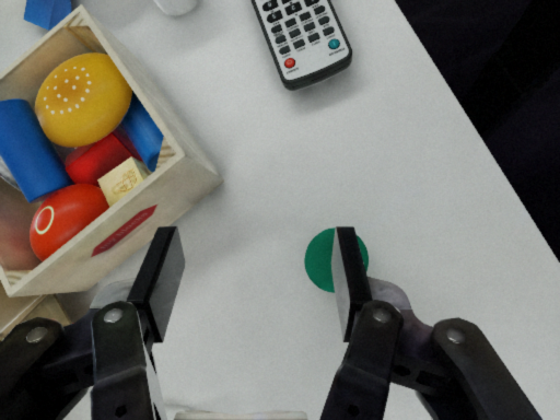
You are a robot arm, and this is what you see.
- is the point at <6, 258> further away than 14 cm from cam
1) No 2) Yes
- 2)
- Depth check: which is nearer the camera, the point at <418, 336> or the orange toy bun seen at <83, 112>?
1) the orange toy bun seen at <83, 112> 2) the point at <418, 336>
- 2)
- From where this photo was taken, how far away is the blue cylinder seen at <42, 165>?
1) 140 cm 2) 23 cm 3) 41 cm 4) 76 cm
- 2)
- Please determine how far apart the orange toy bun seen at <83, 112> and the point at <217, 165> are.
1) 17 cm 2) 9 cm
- 2)
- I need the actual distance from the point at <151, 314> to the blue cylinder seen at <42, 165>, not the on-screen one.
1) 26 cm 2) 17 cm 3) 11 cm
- 2)
